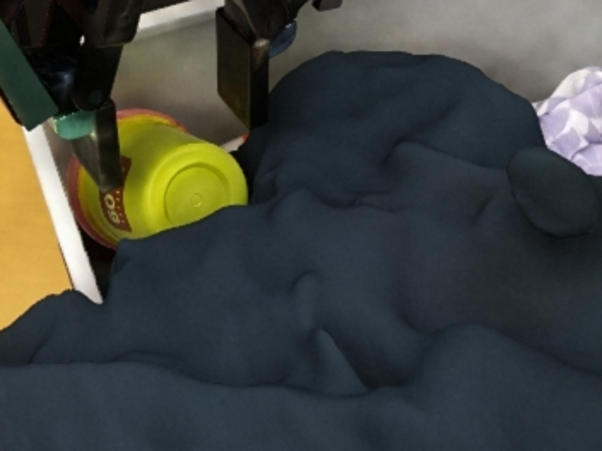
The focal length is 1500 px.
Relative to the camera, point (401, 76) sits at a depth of 52 cm.
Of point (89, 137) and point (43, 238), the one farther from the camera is point (43, 238).
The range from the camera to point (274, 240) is 47 cm.
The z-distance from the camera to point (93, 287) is 45 cm.
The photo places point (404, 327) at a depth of 45 cm.
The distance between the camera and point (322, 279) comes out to 45 cm.
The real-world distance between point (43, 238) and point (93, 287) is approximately 20 cm.
